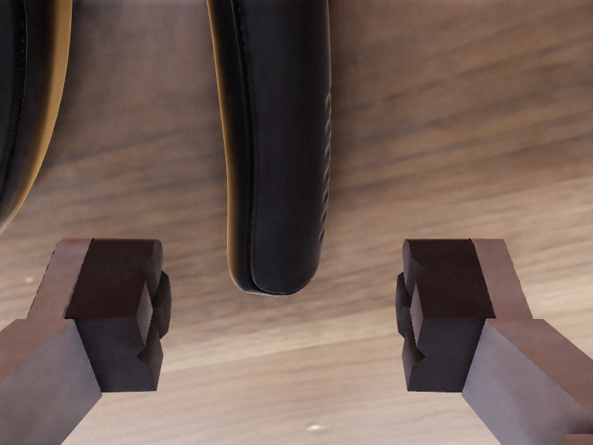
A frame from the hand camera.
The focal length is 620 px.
Depth reading at point (x=223, y=127)?
[A] 10.9 centimeters
[B] 6.2 centimeters
[C] 3.5 centimeters
A
Distance from the black grip strengthener @ (x=265, y=100) to point (x=483, y=80)?
[A] 7.4 centimeters
[B] 4.9 centimeters
B
The black grip strengthener @ (x=265, y=100) is less than 5 centimeters from camera, true?
[A] No
[B] Yes
A
Along the viewing direction, how far away is point (x=242, y=5)?
[A] 6.0 centimeters
[B] 20.0 centimeters
[C] 9.0 centimeters
[D] 13.4 centimeters
C
What depth does the camera see point (x=135, y=22) at?
[A] 11.5 centimeters
[B] 7.9 centimeters
[C] 16.9 centimeters
[D] 24.8 centimeters
A
Give me the direct distance from point (x=242, y=5) to point (x=365, y=133).
[A] 4.9 centimeters
[B] 2.4 centimeters
[C] 1.2 centimeters
[D] 0.6 centimeters
A
Estimate the distance between the camera and point (x=483, y=80).
[A] 5.9 centimeters
[B] 12.3 centimeters
[C] 2.8 centimeters
[D] 25.9 centimeters
B
Give me the range from the camera to point (x=412, y=436).
[A] 21.6 centimeters
[B] 14.5 centimeters
[C] 6.5 centimeters
[D] 9.7 centimeters
A
